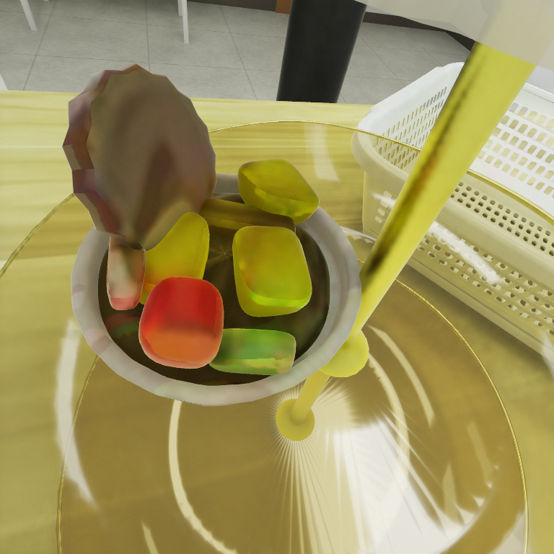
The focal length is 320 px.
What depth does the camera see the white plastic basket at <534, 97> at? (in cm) 32.8
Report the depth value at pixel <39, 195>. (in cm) 27.7
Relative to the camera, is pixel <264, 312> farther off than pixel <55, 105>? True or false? false
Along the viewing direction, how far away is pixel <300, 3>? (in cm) 52.9
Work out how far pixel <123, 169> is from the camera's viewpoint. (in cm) 5.6
